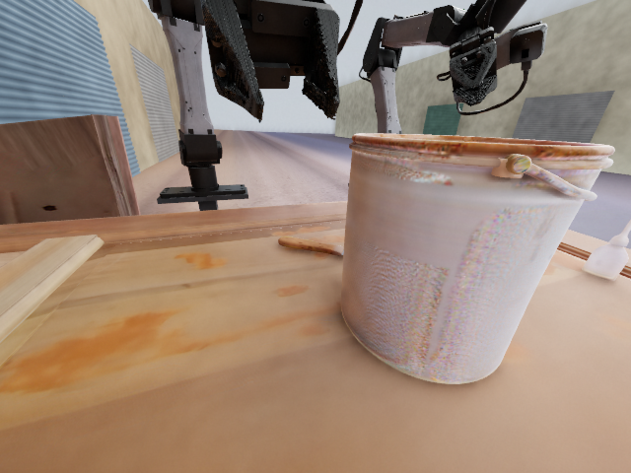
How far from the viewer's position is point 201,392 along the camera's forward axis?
0.189 m

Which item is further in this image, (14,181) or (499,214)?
(14,181)

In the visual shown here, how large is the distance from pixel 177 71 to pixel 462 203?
1.896ft

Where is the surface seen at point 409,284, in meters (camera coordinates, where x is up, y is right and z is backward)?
(-0.035, 0.070, -0.170)

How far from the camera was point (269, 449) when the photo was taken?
156mm

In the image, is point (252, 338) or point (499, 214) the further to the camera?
point (252, 338)

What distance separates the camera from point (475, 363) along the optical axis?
0.185 meters

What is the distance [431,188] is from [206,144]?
1.807 ft

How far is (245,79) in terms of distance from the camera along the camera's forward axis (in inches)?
6.61

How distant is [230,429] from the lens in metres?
0.167

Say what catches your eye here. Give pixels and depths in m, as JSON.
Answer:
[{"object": "small white glue bottle", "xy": [602, 266], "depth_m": 0.335}, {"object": "putty knife", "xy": [333, 248], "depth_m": 0.386}, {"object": "white bucket", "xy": [449, 266], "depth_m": 0.152}]

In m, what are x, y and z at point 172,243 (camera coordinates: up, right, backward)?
(-0.013, -0.246, -0.416)

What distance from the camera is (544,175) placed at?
0.373 feet

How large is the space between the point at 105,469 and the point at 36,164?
6.179 feet

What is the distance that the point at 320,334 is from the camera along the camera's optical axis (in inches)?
9.49

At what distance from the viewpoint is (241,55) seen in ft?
0.538

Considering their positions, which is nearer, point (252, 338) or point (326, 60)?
point (326, 60)

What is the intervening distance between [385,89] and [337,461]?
810mm
